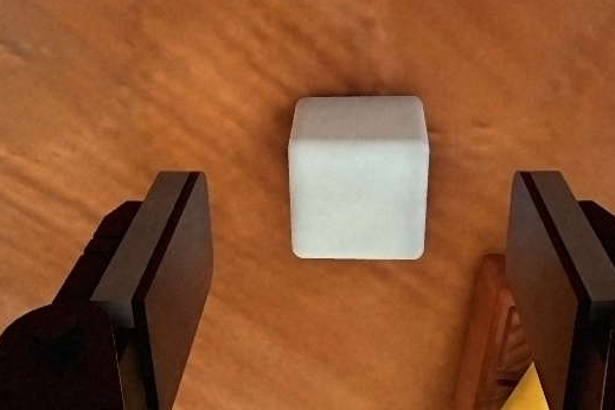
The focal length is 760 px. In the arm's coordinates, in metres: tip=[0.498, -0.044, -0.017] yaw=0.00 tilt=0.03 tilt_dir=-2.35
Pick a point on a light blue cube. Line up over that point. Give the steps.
Light blue cube: at (373, 147)
Going straight down, the gripper lands at: (360, 201)
Error right in the image ≈ 0.002 m
Error up in the image ≈ 0.011 m
Image right, in the arm's axes = (cos(yaw), sin(yaw)) = (cos(0.00), sin(0.00)) = (1.000, 0.000)
Image up, in the arm's axes = (-sin(yaw), cos(yaw)) = (0.000, 1.000)
Move = error right × image right + error up × image up = 0.002 × (1.000, 0.000) + 0.011 × (0.000, 1.000) = (0.002, 0.011) m
New position = tip + move = (0.498, -0.044) + (0.002, 0.011) = (0.500, -0.033) m
Distance to move = √(0.002² + 0.011²) = 0.011 m
Lined up before the move (within 0.02 m)? 0.011 < 0.02, so yes
